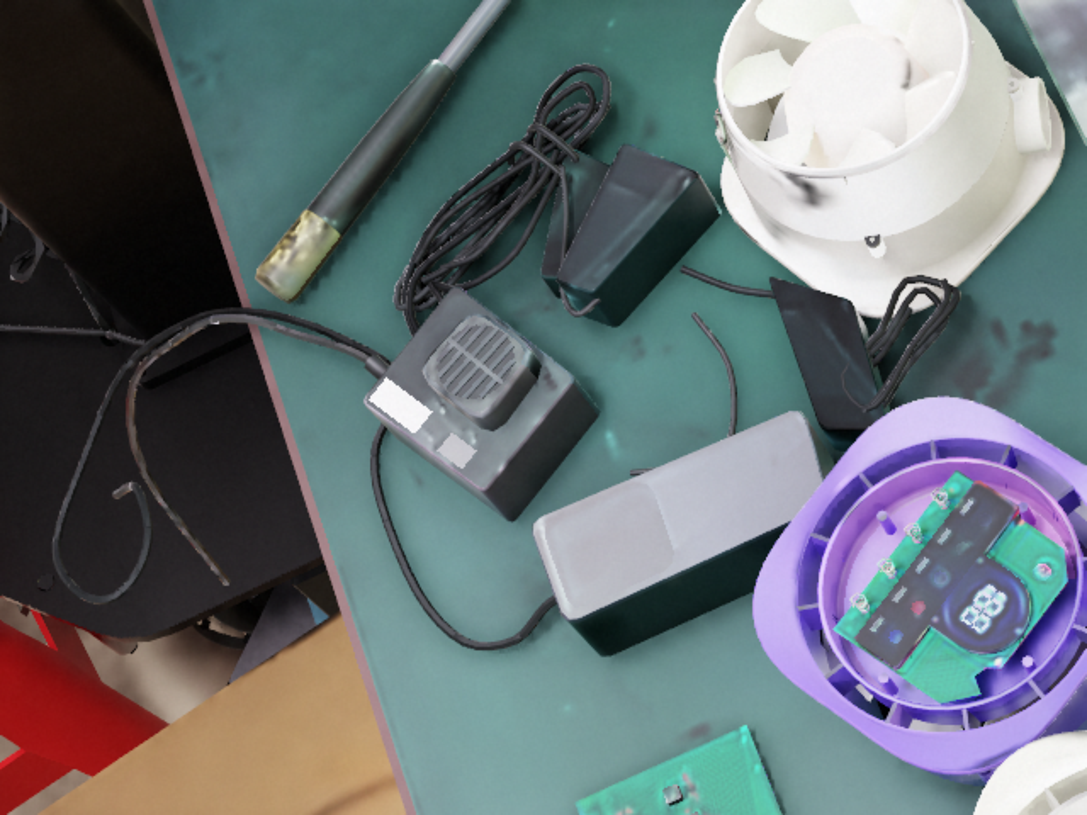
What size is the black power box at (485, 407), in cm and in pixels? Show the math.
True size: about 9.0 cm
Endpoints: (406, 345), (559, 465)
Apparent size = sqrt((559 - 406)^2 + (465 - 345)^2) = 194 px
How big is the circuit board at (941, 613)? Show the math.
True size: about 8.2 cm
Endpoints: (896, 673), (1018, 512)
Apparent size = sqrt((1018 - 896)^2 + (673 - 512)^2) = 202 px
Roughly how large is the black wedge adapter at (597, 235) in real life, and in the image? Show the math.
True size: about 8.2 cm
Endpoints: (550, 288), (667, 159)
Apparent size = sqrt((667 - 550)^2 + (288 - 159)^2) = 174 px
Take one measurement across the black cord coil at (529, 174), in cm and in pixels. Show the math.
True size: about 14.7 cm
Endpoints: (404, 315), (611, 84)
Apparent size = sqrt((611 - 404)^2 + (315 - 84)^2) = 310 px
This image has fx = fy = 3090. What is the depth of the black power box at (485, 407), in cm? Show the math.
Depth = focal length * true size / apparent size = 3090 * 9.0 / 194 = 143.4 cm
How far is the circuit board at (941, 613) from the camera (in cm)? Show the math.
Depth = focal length * true size / apparent size = 3090 * 8.2 / 202 = 125.4 cm
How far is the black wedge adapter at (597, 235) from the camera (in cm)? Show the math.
Depth = focal length * true size / apparent size = 3090 * 8.2 / 174 = 145.6 cm
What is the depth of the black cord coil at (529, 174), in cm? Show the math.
Depth = focal length * true size / apparent size = 3090 * 14.7 / 310 = 146.5 cm
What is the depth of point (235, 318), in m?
1.511
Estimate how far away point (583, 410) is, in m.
1.418
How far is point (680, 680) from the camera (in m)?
1.366
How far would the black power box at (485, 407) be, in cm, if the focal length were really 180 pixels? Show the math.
Depth = focal length * true size / apparent size = 180 * 9.0 / 194 = 8.4 cm
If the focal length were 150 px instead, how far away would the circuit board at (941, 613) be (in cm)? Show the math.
Depth = focal length * true size / apparent size = 150 * 8.2 / 202 = 6.1 cm
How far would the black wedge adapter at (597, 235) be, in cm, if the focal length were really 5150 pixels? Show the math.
Depth = focal length * true size / apparent size = 5150 * 8.2 / 174 = 242.7 cm
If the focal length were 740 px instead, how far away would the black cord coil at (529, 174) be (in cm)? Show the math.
Depth = focal length * true size / apparent size = 740 * 14.7 / 310 = 35.1 cm
